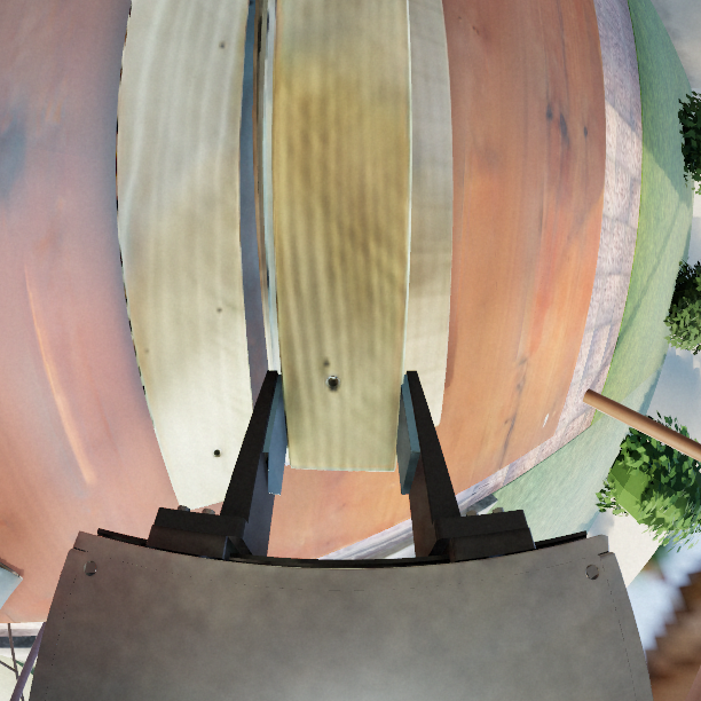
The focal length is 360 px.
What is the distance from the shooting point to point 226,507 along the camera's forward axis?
0.304 feet

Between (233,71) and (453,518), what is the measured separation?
0.598ft

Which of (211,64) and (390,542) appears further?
(390,542)

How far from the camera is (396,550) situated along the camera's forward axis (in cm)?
169.6

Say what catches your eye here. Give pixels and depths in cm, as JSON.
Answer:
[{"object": "wooden plank", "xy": [354, 319], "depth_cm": 12.7}]

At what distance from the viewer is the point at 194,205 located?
130 mm

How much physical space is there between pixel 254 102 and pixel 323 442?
6.03 inches

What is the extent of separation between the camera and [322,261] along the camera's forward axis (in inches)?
4.71

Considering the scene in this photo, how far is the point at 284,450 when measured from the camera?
5.51 inches

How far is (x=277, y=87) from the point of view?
97mm

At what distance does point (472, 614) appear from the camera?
0.063m

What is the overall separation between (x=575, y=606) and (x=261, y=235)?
0.172m

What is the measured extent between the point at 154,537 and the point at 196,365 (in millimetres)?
88

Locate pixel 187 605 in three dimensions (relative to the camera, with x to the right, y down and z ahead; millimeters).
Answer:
(-38, 59, 63)

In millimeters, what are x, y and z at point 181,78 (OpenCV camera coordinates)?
(-68, -111, 106)

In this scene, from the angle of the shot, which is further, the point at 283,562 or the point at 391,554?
the point at 391,554

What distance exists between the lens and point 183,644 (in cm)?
5.6

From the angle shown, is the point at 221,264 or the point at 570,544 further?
the point at 221,264
